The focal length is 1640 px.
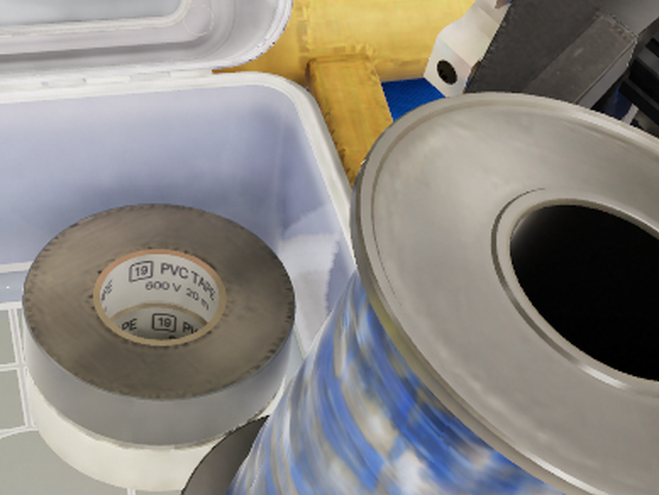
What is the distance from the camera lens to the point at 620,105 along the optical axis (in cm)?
31.6

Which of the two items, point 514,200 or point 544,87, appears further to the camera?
point 544,87

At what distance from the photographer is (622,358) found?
0.26 meters

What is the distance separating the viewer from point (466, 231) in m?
0.23

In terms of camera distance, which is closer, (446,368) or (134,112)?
(446,368)

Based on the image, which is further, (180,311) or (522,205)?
(180,311)

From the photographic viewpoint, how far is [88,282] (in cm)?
45.1

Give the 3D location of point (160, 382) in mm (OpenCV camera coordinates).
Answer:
(-44, 35, 428)

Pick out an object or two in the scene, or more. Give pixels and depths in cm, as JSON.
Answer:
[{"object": "gray tape roll", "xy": [97, 355], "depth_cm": 43.2}]

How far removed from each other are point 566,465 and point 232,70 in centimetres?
36.7

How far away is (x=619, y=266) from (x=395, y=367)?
0.05 m

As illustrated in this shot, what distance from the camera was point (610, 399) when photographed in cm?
21.8

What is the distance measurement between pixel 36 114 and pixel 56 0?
9.0cm

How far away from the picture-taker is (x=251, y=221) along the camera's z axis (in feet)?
1.65

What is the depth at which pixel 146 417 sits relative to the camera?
1.405ft

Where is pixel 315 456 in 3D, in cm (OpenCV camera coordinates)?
(-0.2, 3.1, 24.2)

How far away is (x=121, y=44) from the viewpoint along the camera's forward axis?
1.765 ft

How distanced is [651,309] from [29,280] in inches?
9.29
